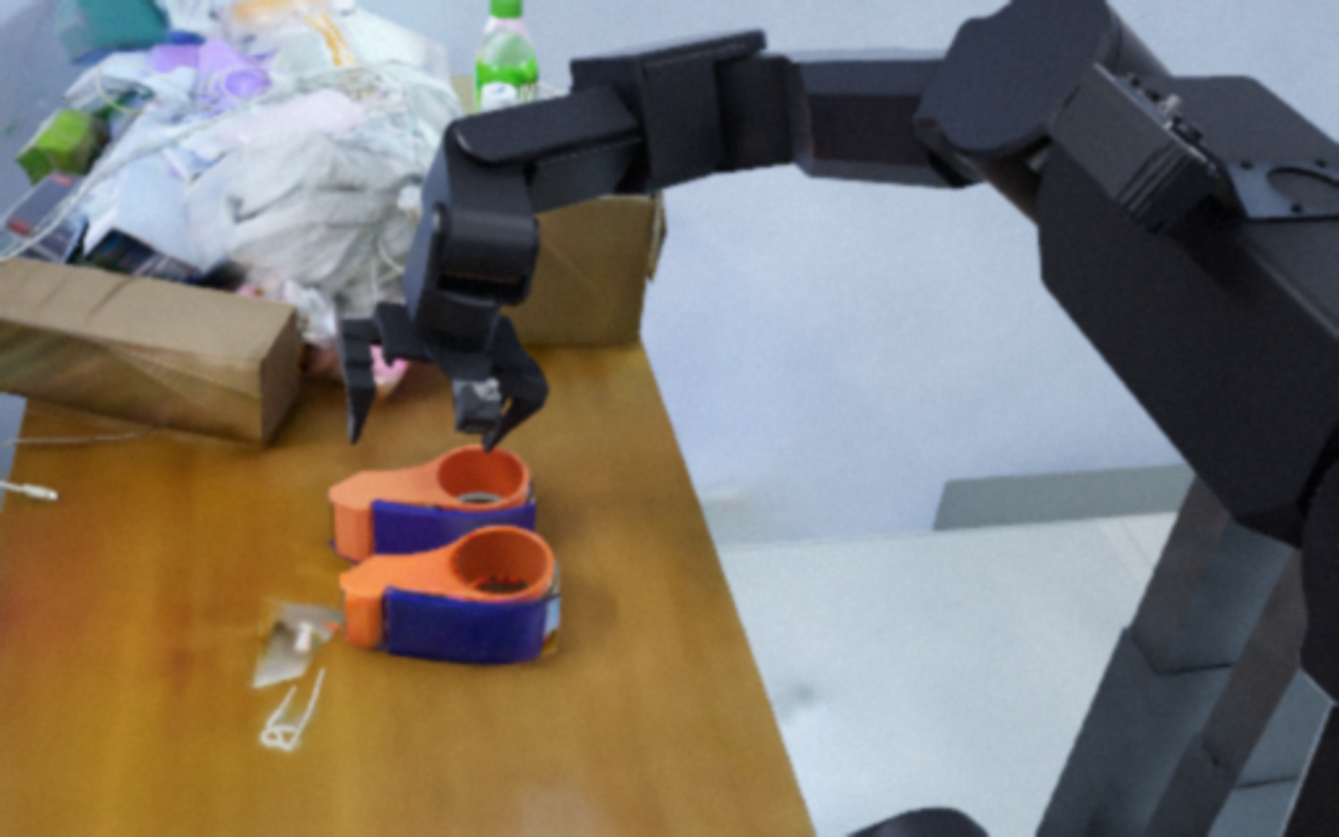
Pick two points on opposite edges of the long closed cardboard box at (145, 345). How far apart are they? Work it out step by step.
True size ≈ 12.0 cm
Edges: (132, 420), (157, 280)
Size in pixels = √((157 − 132)² + (420 − 280)²) = 142 px
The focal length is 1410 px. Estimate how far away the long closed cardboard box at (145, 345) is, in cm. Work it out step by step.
Depth = focal length × true size ÷ size in pixels = 1410 × 12.0 ÷ 142 = 119.2 cm
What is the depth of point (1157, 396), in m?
0.705
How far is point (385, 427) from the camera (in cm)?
123.0
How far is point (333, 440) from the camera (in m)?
1.209
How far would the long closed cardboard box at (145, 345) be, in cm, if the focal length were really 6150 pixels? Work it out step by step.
Depth = focal length × true size ÷ size in pixels = 6150 × 12.0 ÷ 142 = 519.7 cm
